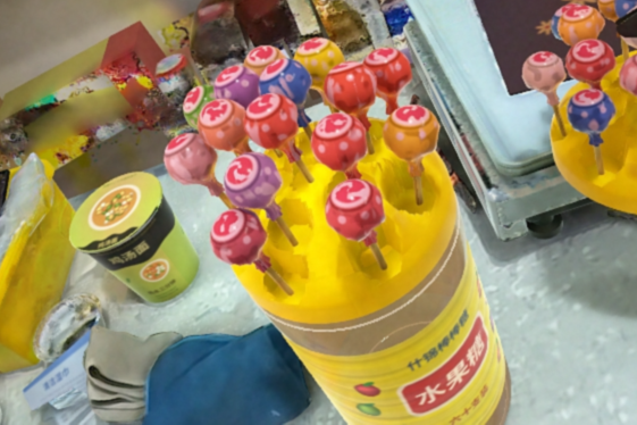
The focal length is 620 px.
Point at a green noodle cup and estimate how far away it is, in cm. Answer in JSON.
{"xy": [134, 207], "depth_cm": 62.8}
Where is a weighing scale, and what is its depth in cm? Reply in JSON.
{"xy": [447, 17], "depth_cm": 65.9}
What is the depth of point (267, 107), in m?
0.279
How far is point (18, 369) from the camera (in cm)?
69.3
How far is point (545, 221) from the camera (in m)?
0.548
